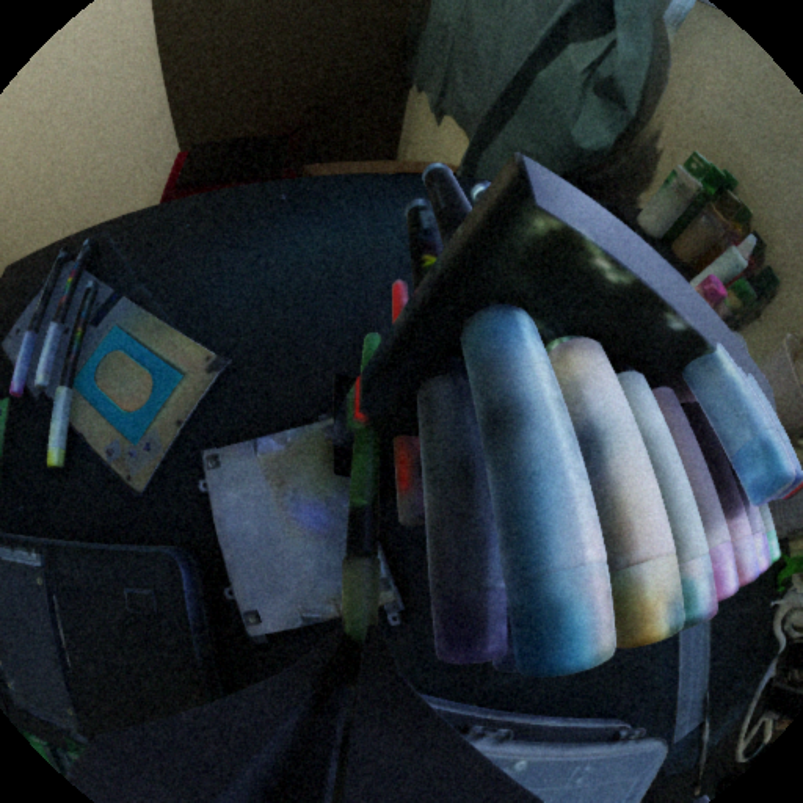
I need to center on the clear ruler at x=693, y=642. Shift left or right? right
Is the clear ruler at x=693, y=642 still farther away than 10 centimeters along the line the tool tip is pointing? no
